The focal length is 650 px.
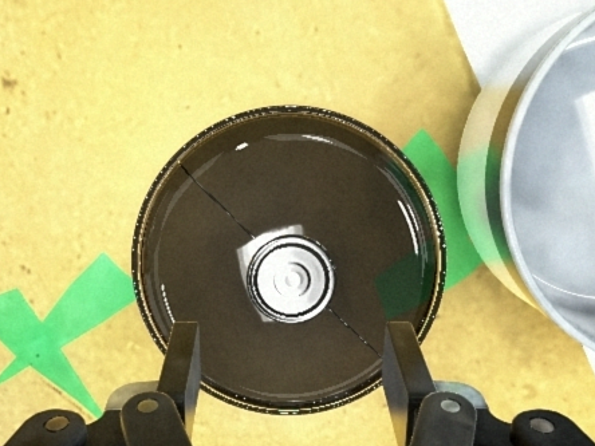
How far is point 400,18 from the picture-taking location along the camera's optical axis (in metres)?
0.25

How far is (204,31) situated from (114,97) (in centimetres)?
4.3

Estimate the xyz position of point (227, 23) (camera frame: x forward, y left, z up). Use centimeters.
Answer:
(24.9, 2.7, 7.7)

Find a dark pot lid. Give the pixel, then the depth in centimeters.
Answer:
(290, 206), 24.0 centimeters

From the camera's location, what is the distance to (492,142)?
21.3 cm

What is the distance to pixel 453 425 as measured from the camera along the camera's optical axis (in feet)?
0.46

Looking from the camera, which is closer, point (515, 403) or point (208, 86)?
point (208, 86)

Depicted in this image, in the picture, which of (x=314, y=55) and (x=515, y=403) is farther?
(x=515, y=403)

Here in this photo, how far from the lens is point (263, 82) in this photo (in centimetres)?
25.2

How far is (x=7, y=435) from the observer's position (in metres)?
0.27

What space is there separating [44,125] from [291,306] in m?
0.12

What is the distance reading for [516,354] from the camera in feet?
0.89

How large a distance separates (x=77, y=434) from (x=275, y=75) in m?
0.16

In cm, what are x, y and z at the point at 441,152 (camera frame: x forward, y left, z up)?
(25.9, -5.6, 2.8)

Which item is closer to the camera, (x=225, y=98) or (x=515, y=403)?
(x=225, y=98)

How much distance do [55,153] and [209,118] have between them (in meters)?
0.06

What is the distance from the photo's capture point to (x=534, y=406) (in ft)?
0.90

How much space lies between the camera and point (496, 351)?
0.27 m
